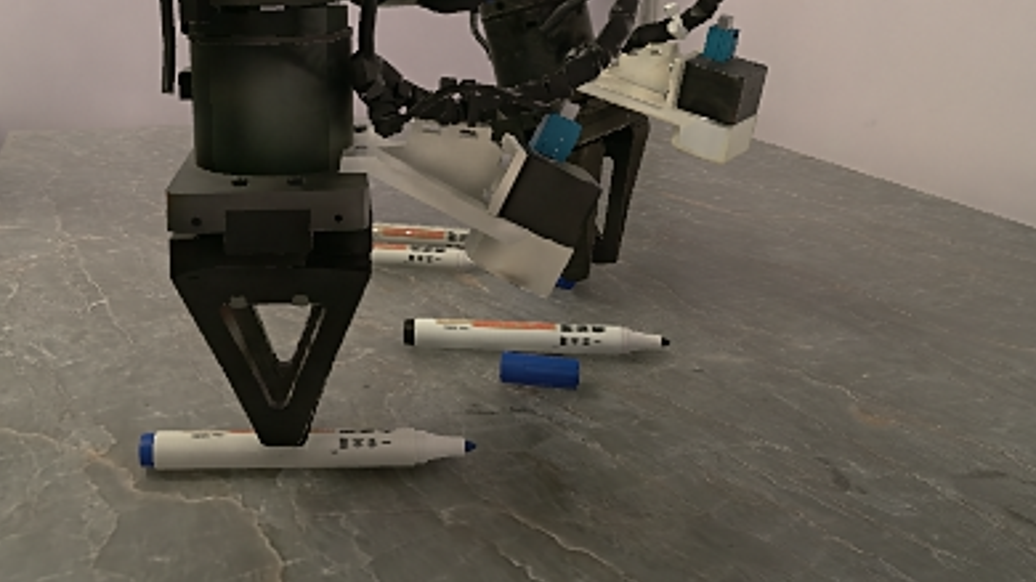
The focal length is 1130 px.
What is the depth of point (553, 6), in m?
0.581
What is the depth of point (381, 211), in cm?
81.0
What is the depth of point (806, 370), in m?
0.520
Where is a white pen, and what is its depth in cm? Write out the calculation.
Pixel: (580, 336)
Edges: (403, 331), (669, 342)
Apparent span = √((669 − 403)² + (342 − 331)²) = 266 px
Real span ≈ 12.6 cm
Distance from the camera = focal length × real span ÷ apparent span = 1130 × 12.6 ÷ 266 = 53.5 cm
